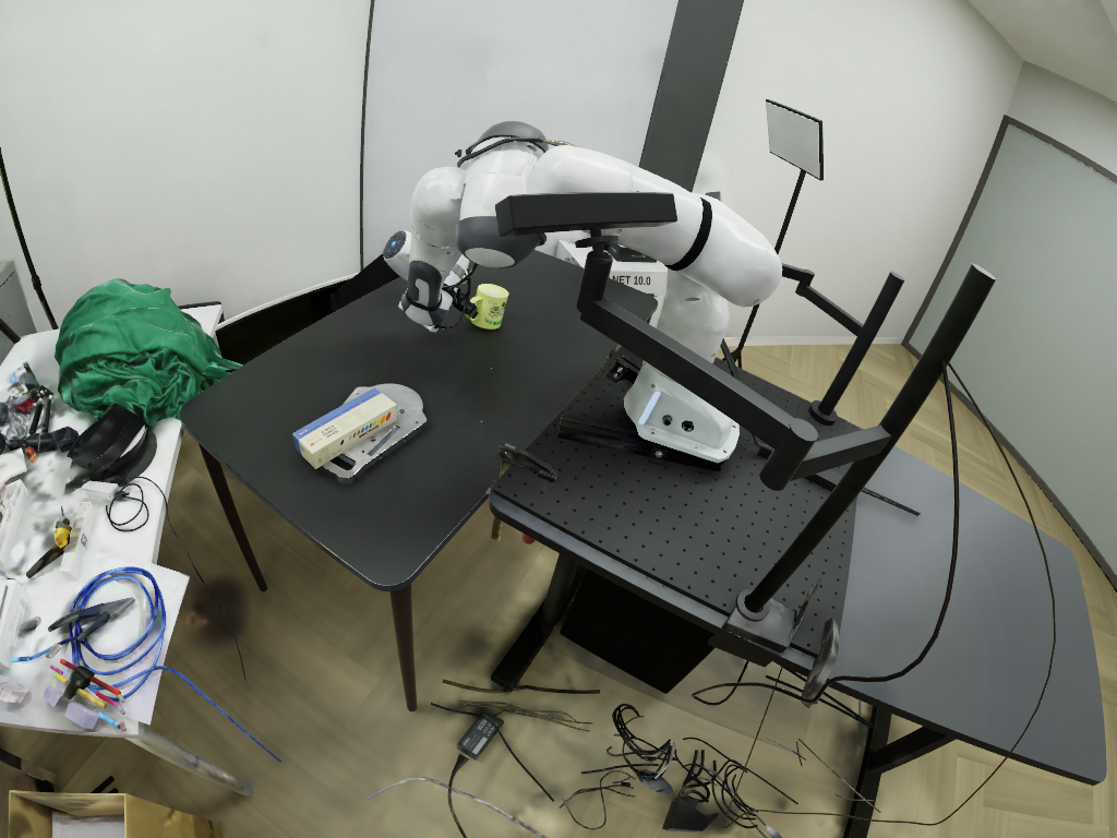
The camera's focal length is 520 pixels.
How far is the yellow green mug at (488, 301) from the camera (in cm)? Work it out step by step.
True span ≈ 12.2 cm
Endpoints: (480, 327), (494, 284)
Span in the image = sqrt((494 - 480)^2 + (327 - 284)^2) = 45 px
Depth = focal length * true span / span in the image = 520 * 12.2 / 45 = 141.0 cm
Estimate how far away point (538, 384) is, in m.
1.235
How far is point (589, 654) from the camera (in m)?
1.518
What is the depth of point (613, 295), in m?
1.652
